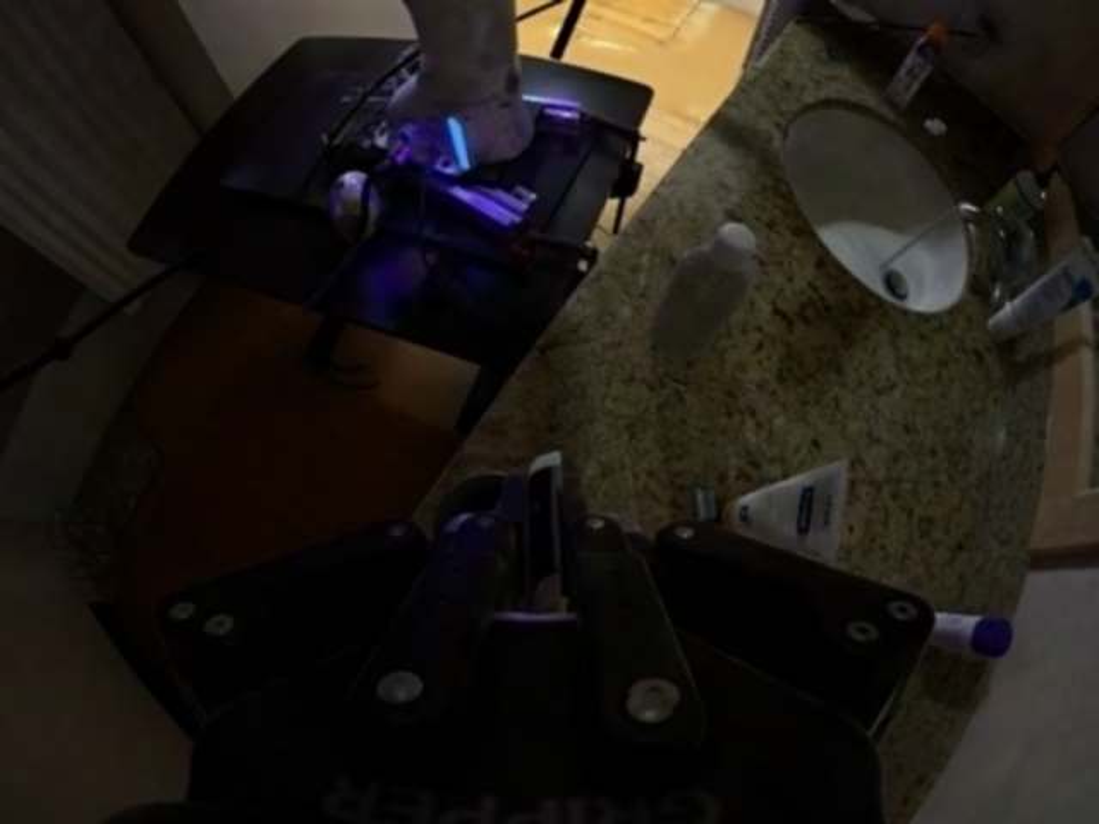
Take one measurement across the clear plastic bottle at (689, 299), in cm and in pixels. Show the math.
Actual size ≈ 5.5 cm
Opposite edges: (666, 286), (726, 322)
Apparent size = √((726 - 666)² + (322 - 286)²) = 70 px
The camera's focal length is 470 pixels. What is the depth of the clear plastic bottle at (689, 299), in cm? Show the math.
Depth = focal length · actual size / apparent size = 470 · 5.5 / 70 = 36.9 cm
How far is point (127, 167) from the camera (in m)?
0.881
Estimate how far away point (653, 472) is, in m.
0.403
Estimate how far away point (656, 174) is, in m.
1.538
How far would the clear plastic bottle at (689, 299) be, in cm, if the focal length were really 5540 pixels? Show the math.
Depth = focal length · actual size / apparent size = 5540 · 5.5 / 70 = 435.3 cm
